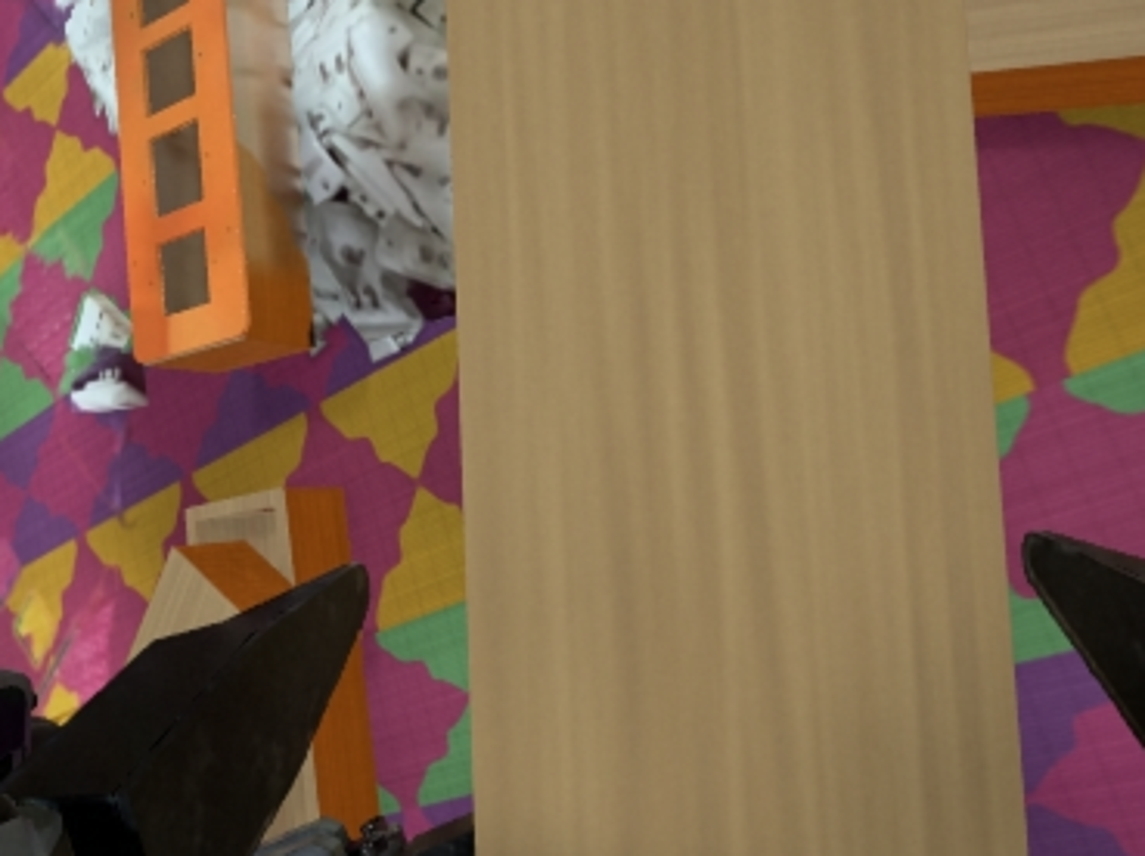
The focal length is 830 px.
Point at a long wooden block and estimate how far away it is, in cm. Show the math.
Position in the image: (736, 674)
Opposite edges: (459, 354), (989, 323)
Size in pixels = sqrt((989 - 459)**2 + (354 - 323)**2) = 531 px
True size ~ 7.6 cm
Depth = focal length * true size / size in pixels = 830 * 7.6 / 531 = 11.9 cm
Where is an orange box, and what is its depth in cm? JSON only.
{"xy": [290, 302], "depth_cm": 39.1}
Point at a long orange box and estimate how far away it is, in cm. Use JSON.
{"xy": [206, 13], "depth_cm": 37.8}
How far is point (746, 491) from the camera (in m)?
0.118
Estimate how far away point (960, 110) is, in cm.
12.1
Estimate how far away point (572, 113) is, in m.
0.122
